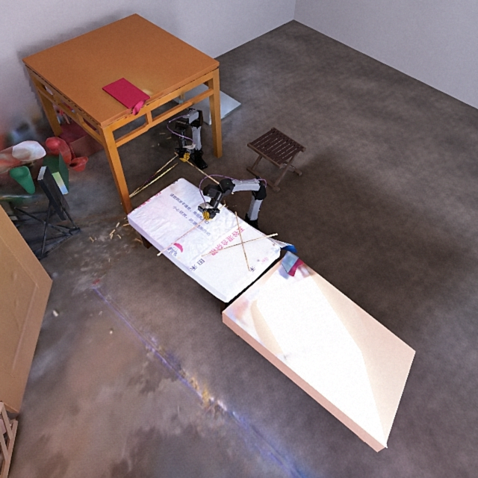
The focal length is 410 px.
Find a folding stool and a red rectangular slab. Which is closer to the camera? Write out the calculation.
Folding stool: at (272, 159), depth ≈ 291.8 cm
Red rectangular slab: at (139, 98), depth ≈ 241.9 cm
Comparison: 241.9 < 291.8
Closer to the camera: red rectangular slab
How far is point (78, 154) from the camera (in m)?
3.208
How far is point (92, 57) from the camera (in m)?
2.694
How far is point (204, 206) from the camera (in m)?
2.393
